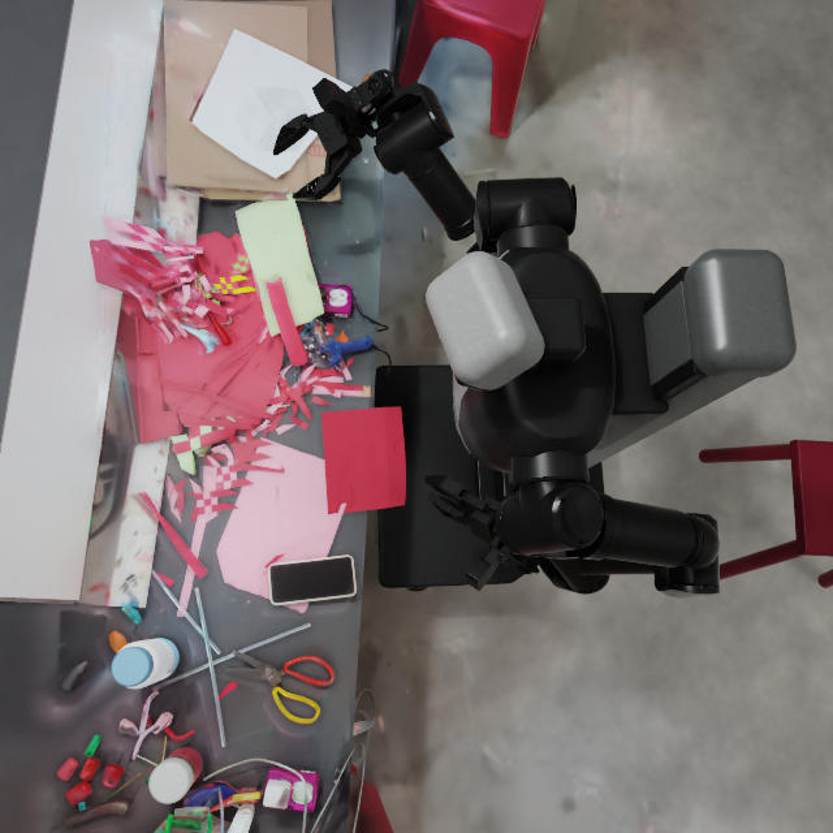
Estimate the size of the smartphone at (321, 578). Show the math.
Actual span ≈ 16.7 cm
Opposite edges: (269, 585), (355, 575)
Span in pixels = sqrt((355 - 269)^2 + (585 - 575)^2) = 87 px
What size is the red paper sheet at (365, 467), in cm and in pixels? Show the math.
Actual span ≈ 21.1 cm
Opposite edges: (361, 408), (368, 510)
Span in pixels = sqrt((368 - 361)^2 + (510 - 408)^2) = 102 px
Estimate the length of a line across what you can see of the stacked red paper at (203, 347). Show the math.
Actual span ≈ 22.6 cm
Opposite edges: (156, 360), (263, 331)
Span in pixels = sqrt((263 - 156)^2 + (360 - 331)^2) = 111 px
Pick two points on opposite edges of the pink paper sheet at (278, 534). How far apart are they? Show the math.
Actual span ≈ 29.7 cm
Opposite edges: (255, 594), (310, 454)
Span in pixels = sqrt((310 - 255)^2 + (594 - 454)^2) = 150 px
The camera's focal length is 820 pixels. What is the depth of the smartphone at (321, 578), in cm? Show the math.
Distance from the camera = focal length * actual span / span in pixels = 820 * 16.7 / 87 = 157.4 cm
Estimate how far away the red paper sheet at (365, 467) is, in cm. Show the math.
Distance from the camera = focal length * actual span / span in pixels = 820 * 21.1 / 102 = 169.6 cm
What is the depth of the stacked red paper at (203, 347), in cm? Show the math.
Distance from the camera = focal length * actual span / span in pixels = 820 * 22.6 / 111 = 167.0 cm
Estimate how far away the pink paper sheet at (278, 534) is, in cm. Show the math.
Distance from the camera = focal length * actual span / span in pixels = 820 * 29.7 / 150 = 162.4 cm
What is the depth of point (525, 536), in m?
1.103
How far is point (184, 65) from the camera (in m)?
1.829
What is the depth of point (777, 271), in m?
0.986
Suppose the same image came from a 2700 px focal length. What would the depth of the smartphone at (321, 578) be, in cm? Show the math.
Distance from the camera = focal length * actual span / span in pixels = 2700 * 16.7 / 87 = 518.3 cm
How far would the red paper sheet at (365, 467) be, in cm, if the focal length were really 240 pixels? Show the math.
Distance from the camera = focal length * actual span / span in pixels = 240 * 21.1 / 102 = 49.6 cm
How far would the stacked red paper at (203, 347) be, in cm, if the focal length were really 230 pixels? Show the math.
Distance from the camera = focal length * actual span / span in pixels = 230 * 22.6 / 111 = 46.8 cm
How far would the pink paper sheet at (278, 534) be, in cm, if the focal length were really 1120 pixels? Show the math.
Distance from the camera = focal length * actual span / span in pixels = 1120 * 29.7 / 150 = 221.8 cm
